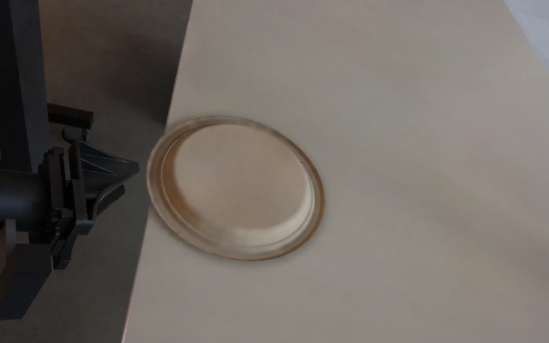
| the light brown plate at (x=231, y=213)–the spot at pixel (x=153, y=36) distance | 159.2 cm |
| depth order the light brown plate at (x=231, y=213) vs the spot at pixel (x=56, y=81) - farther | The spot at pixel (x=56, y=81) |
| the spot at pixel (x=153, y=36) camera range | 194.8 cm |
